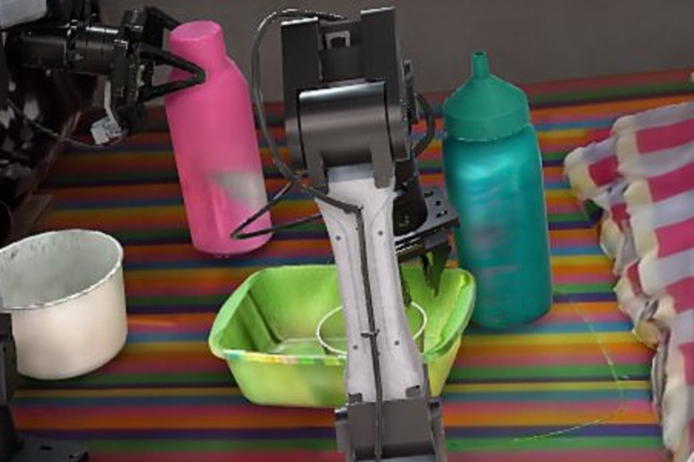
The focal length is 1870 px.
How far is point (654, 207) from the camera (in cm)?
203.9
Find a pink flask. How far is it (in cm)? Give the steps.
Position in the image: (218, 128)
Endpoints: (193, 21), (233, 256)
Size in pixels = √((233 − 193)² + (256 − 21)²) = 238 px
Physical size ≈ 27.2 cm
Distance from the camera = focal length × physical size / size in pixels = 1870 × 27.2 / 238 = 213.7 cm
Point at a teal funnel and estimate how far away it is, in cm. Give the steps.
Position in the image: (482, 102)
Endpoints: (453, 136), (506, 83)
Size in pixels = √((506 − 453)² + (136 − 83)²) = 75 px
Physical size ≈ 7.3 cm
Distance from the camera = focal length × physical size / size in pixels = 1870 × 7.3 / 75 = 182.0 cm
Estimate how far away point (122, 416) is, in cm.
190.5
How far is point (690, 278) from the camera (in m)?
1.88
